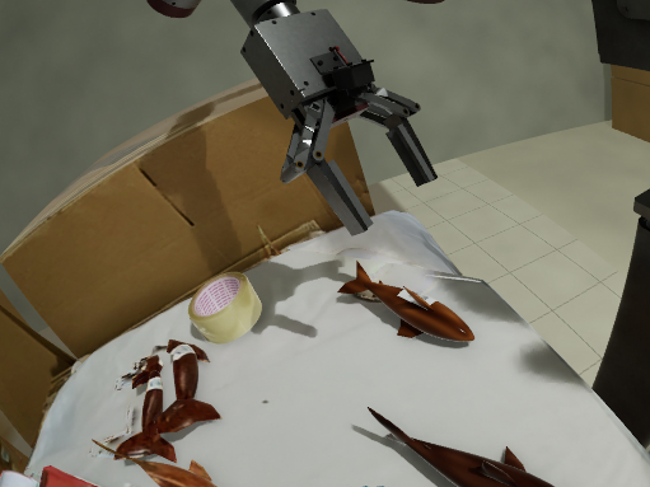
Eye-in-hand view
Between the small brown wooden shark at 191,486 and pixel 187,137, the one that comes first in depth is the small brown wooden shark at 191,486.
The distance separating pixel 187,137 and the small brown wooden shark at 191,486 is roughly 48.9 cm.
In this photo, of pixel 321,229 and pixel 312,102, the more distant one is pixel 321,229.
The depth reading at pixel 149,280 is 61.5 cm.
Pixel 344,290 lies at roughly 45.9 cm from the camera.
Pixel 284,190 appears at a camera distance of 62.2 cm.
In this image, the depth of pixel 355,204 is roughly 28.3 cm.
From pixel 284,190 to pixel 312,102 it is 34.9 cm.
